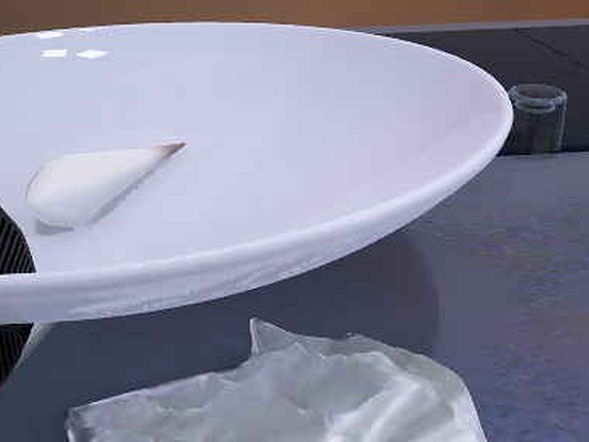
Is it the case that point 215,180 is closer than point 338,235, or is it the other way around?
point 338,235

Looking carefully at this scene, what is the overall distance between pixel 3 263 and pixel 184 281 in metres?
0.056

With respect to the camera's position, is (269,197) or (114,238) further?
(269,197)

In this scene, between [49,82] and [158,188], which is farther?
[49,82]

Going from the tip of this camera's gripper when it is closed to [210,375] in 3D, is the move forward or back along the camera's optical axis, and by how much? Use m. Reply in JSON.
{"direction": "forward", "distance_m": 0.097}

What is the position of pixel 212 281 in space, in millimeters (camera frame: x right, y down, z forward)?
(-18, 14, 139)

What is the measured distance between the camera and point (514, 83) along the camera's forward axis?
67.2cm

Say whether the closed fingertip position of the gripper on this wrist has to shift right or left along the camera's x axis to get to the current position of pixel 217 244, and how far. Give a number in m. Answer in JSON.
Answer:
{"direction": "right", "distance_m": 0.059}

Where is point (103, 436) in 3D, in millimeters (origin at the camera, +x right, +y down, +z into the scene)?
(-76, 86, 249)

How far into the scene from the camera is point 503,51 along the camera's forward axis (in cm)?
78.7

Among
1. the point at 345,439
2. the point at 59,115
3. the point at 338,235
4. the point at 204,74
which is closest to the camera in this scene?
the point at 338,235

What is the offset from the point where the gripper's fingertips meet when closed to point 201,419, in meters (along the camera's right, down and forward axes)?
(0.049, 0.057, 0.077)

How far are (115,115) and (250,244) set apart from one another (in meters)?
0.248

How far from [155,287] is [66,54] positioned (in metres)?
0.295

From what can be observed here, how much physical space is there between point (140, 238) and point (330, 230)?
107mm

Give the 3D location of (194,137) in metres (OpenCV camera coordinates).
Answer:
(-0.053, -0.044, 0.330)

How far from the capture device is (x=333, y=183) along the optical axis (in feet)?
0.865

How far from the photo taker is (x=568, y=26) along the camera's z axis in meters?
0.898

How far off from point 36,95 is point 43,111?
0.58 inches

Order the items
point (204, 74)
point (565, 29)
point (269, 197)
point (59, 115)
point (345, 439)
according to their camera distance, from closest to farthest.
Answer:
point (345, 439), point (269, 197), point (59, 115), point (204, 74), point (565, 29)

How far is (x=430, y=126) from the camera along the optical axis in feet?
0.894

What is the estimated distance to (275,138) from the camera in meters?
0.321

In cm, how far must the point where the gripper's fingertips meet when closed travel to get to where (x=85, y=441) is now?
10.0

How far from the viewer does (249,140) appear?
32.3 cm

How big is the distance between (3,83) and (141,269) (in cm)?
27.9

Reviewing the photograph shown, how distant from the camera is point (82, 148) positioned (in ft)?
1.042

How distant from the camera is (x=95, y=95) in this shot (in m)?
0.369
